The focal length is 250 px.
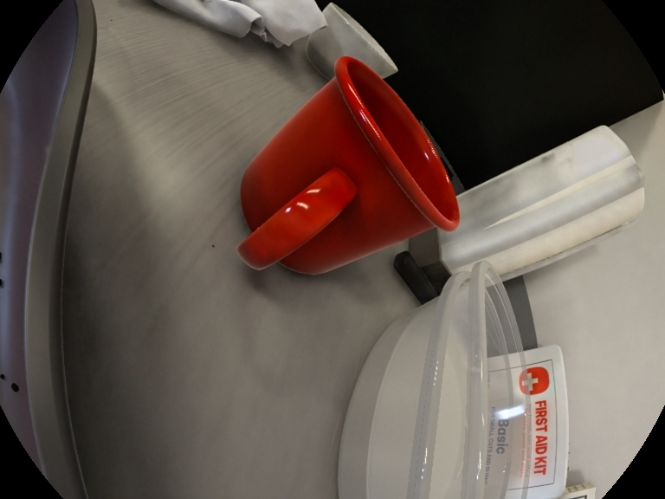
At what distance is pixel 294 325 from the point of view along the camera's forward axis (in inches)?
4.76

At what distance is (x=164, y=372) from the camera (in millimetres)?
70

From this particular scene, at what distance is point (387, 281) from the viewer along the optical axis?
0.651 ft

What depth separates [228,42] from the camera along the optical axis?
159mm

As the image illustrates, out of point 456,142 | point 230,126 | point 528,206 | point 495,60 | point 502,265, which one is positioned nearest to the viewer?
point 230,126

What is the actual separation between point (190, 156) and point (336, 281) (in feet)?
0.362

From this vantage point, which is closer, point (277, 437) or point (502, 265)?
point (277, 437)

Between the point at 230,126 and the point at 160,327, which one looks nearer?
the point at 160,327

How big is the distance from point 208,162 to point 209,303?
0.236 feet

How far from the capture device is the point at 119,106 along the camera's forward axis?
81 mm

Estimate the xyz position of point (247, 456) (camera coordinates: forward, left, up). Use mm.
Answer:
(76, 35, -85)

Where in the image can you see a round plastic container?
(399,374)

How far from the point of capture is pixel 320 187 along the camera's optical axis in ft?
0.229

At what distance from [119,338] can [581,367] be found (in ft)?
1.601

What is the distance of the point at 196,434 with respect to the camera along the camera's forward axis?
0.067m

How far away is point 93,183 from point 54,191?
0.071 meters

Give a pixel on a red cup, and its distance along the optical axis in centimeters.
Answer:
(347, 142), 7.5 centimeters

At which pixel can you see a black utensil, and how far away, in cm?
(404, 270), 20.7 cm

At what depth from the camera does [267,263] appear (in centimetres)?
7.6

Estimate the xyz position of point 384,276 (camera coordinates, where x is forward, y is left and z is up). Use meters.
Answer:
(0.197, -0.041, -0.022)
